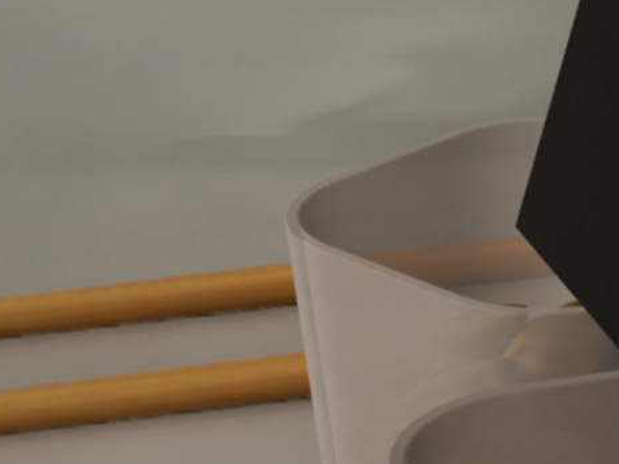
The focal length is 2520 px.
From where this photo was taken, how far away is the spot at pixel (14, 96)?
That's 0.599 m.
What is the distance between the camera and the spot at pixel (587, 0)?
Roughly 0.250 m.
Tell me which of the spot at pixel (16, 209) and the spot at pixel (85, 392) is more distant from the lens.
Farther: the spot at pixel (16, 209)
Distance of the spot at pixel (18, 310) from camera < 0.6 m?
yes
Camera-to-spot at pixel (229, 289) range?
It's roughly 0.474 m from the lens.
distance from the spot at pixel (294, 127) to the spot at pixel (18, 310)?
approx 0.117 m
